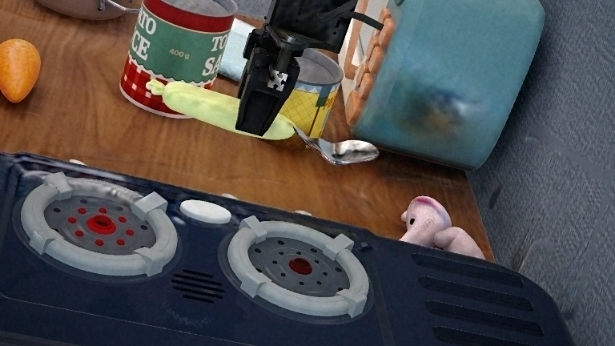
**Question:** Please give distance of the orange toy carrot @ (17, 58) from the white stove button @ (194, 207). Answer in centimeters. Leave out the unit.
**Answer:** 20.3

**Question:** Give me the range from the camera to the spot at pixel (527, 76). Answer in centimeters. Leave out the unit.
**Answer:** 93.5

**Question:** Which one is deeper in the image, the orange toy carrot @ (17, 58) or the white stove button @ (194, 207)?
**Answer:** orange toy carrot

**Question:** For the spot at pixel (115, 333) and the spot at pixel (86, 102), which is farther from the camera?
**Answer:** spot at pixel (86, 102)

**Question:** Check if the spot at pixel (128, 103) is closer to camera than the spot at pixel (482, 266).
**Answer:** No.

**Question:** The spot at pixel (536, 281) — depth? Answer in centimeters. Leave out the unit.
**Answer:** 83.0

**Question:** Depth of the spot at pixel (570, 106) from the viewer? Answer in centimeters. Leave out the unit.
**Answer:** 84.4

